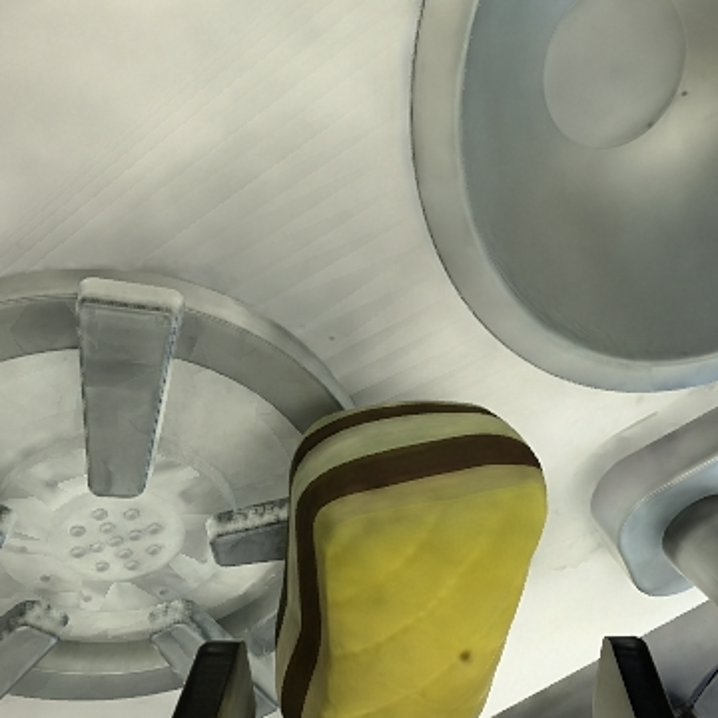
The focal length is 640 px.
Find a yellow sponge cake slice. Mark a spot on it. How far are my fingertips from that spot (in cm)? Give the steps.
Where the fingertips would meet: at (420, 645), depth ≈ 12.1 cm
Yellow sponge cake slice: at (391, 611), depth ≈ 11.3 cm
Forward = object depth − fingertip depth = 11.3 − 12.1 = -0.8 cm
Right of the fingertips ≈ -0.5 cm
Down from the fingertips ≈ -1.0 cm
Total distance = √(forward² + right² + down²) = √((-0.8)² + (-0.5)² + (-1.0)²) = 1.4 cm
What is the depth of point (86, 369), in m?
0.120
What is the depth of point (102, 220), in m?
0.133
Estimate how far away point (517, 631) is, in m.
0.239
